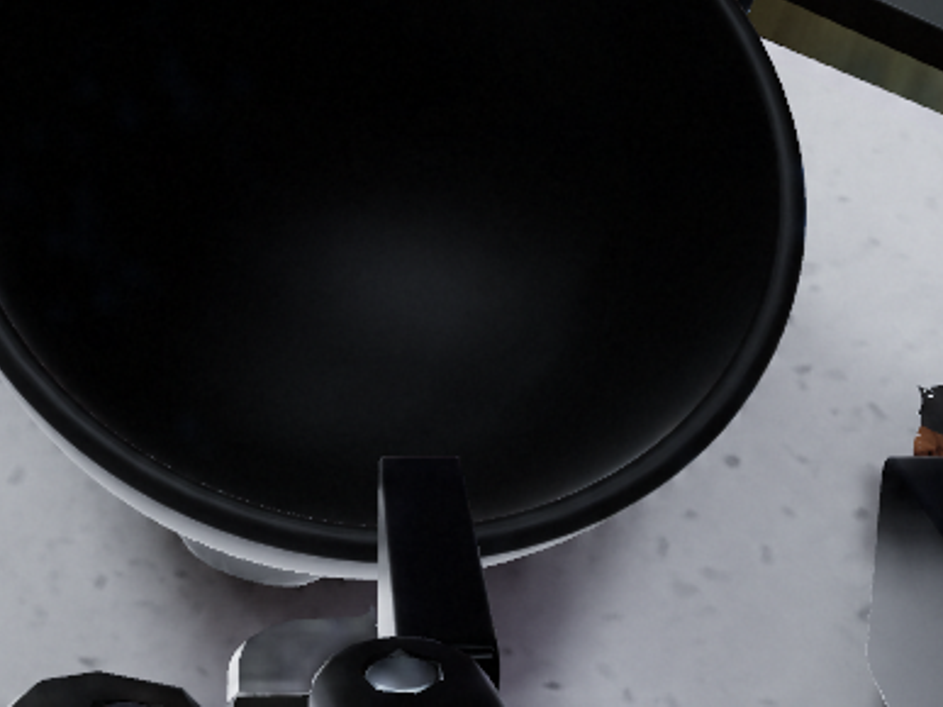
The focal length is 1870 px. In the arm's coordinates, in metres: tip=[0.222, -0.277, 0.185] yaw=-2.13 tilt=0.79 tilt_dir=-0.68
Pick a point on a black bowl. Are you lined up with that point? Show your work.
Black bowl: at (315, 54)
Where the gripper would land if lowered straight down: below the image
Gap right in the image ≈ -0.020 m
Gap up in the image ≈ 0.118 m
Image right, in the arm's axes = (cos(yaw), sin(yaw)) = (cos(-2.13), sin(-2.13)) = (-0.531, -0.848)
Image up, in the arm's axes = (-sin(yaw), cos(yaw)) = (0.848, -0.531)
Move = gap right * image right + gap up * image up = -0.020 * (-0.531, -0.848) + 0.118 * (0.848, -0.531) = (0.111, -0.046) m
Goal = tip + move = (0.222, -0.277) + (0.111, -0.046) = (0.333, -0.323) m
Distance to move = sqrt(0.111^2 + (-0.046)^2) = 0.120 m
Lined up (within 0.02 m)? 0.120 >= 0.02, so no
